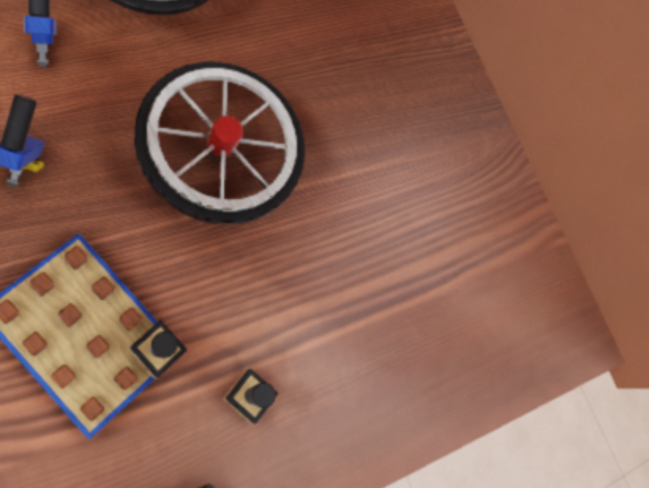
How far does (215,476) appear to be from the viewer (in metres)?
0.473

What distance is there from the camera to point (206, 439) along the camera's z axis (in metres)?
0.477

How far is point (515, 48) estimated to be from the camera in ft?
2.152

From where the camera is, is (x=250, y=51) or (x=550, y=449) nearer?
(x=250, y=51)

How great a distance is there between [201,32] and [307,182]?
0.584 ft

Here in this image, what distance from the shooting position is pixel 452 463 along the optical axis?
157.7cm

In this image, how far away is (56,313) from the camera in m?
0.441

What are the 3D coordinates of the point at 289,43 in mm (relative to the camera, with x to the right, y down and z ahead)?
(-38, -202, 605)

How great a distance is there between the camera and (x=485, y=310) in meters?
0.611

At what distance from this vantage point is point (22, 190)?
18.45 inches

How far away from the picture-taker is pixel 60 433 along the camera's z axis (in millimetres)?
436

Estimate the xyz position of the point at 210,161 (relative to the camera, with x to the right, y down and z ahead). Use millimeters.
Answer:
(-105, -75, 539)

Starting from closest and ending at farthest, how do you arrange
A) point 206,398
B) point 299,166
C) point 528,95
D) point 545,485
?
point 206,398 < point 299,166 < point 528,95 < point 545,485

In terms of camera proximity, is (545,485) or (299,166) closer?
(299,166)

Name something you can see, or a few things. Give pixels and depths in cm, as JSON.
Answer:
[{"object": "big wheel", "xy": [157, 165], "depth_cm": 47.0}, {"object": "studded rectangular board", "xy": [75, 362], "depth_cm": 43.8}, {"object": "geared crank", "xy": [19, 147], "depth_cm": 41.3}]

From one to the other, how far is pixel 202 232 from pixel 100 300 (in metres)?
0.108

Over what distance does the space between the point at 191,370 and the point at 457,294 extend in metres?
0.268

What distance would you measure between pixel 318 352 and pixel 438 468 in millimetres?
1160
